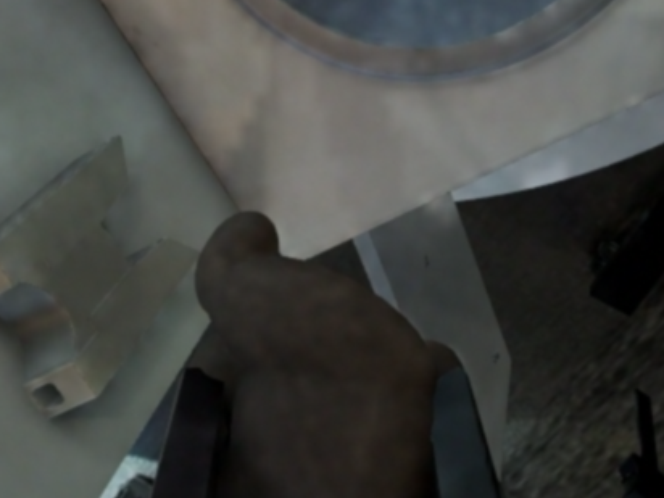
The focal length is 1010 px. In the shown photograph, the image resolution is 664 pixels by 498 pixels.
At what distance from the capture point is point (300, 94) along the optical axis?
1.157 feet

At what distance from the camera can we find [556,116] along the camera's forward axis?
33.7cm

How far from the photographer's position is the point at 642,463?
2.819 ft

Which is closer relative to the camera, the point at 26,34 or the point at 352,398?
the point at 352,398

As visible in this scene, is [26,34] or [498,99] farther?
[498,99]

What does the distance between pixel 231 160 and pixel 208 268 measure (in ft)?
0.809

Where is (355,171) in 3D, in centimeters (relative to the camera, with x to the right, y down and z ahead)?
(0.8, -2.8, 36.1)

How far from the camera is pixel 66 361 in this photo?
242 mm

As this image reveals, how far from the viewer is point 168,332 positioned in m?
0.309

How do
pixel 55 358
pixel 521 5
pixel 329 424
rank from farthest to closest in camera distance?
1. pixel 521 5
2. pixel 55 358
3. pixel 329 424

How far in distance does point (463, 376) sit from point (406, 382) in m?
0.012

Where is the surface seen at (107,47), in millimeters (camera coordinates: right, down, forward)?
(-78, -70, 345)

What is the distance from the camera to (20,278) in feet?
0.773

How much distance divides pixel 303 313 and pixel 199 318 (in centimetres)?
21.2

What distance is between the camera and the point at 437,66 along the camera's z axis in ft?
1.102

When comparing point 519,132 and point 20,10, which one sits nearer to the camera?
point 20,10

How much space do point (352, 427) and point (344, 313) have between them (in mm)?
13

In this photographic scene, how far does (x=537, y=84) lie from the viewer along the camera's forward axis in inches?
13.12

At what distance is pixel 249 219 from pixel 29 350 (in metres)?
0.142

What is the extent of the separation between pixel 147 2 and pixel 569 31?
0.472 ft

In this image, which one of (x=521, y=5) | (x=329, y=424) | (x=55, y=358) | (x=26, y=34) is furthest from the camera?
(x=521, y=5)

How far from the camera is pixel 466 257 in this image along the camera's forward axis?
65.4cm

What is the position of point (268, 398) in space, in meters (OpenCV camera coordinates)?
(-0.008, 0.018, 0.120)
